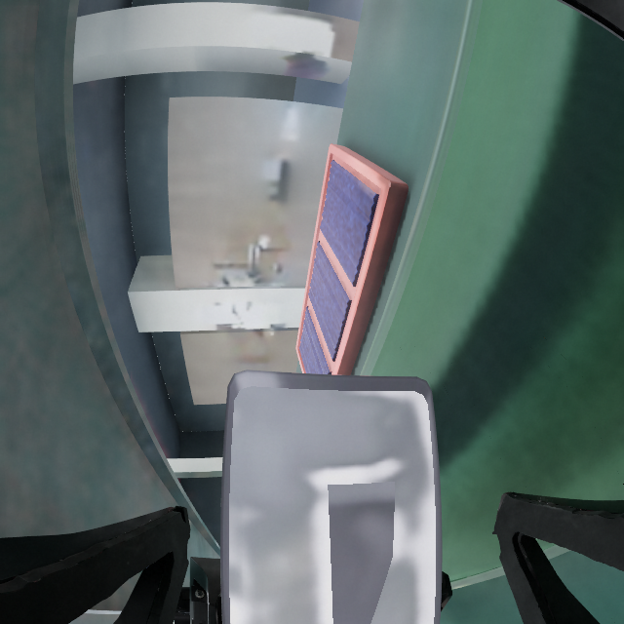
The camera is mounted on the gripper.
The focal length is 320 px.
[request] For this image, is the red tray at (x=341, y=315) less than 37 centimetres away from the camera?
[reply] nope
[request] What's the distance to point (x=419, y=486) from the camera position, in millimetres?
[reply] Approximately 108 millimetres.
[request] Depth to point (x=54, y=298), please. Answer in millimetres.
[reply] About 271 millimetres.
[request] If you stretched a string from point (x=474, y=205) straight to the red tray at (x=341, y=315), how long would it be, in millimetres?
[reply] About 340 millimetres, straight-line.
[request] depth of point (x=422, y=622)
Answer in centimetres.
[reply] Roughly 7.8 centimetres.
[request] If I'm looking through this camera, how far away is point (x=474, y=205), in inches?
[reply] About 11.5 inches.
